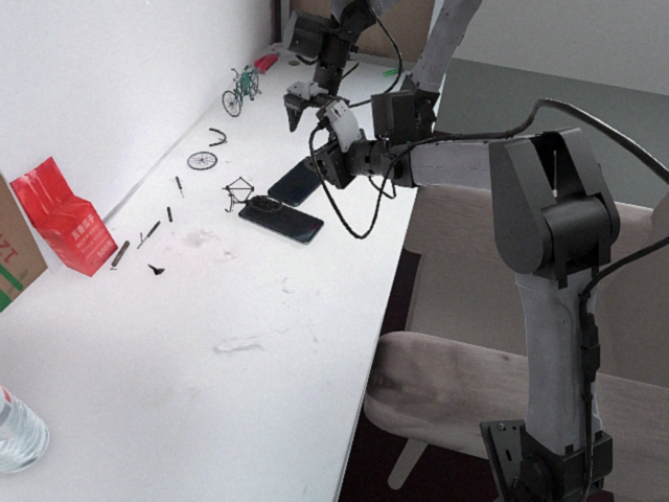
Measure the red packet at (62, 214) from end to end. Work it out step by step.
True size ≈ 20.0 cm
Endpoints: (27, 172), (103, 264)
Apparent size = √((103 - 27)² + (264 - 172)²) = 119 px
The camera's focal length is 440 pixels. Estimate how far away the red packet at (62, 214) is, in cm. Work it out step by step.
Depth = focal length · true size / apparent size = 440 · 20.0 / 119 = 73.9 cm
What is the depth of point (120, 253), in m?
0.805
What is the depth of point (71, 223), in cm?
69.8
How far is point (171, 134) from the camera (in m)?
1.022
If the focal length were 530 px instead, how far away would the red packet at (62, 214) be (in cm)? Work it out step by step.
Depth = focal length · true size / apparent size = 530 · 20.0 / 119 = 89.1 cm
